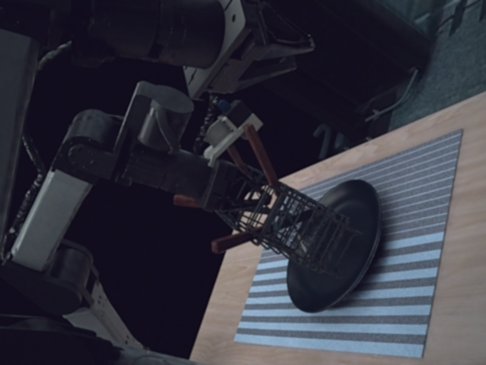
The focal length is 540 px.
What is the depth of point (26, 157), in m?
1.877
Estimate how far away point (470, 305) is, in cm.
55.9
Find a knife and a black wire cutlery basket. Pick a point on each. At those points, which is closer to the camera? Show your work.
Knife: pixel (248, 130), depth ≈ 64.2 cm
Black wire cutlery basket: pixel (298, 258), depth ≈ 70.9 cm
Compare the depths: 64.2 < 70.9
Closer to the camera: knife
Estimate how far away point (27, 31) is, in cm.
34.3
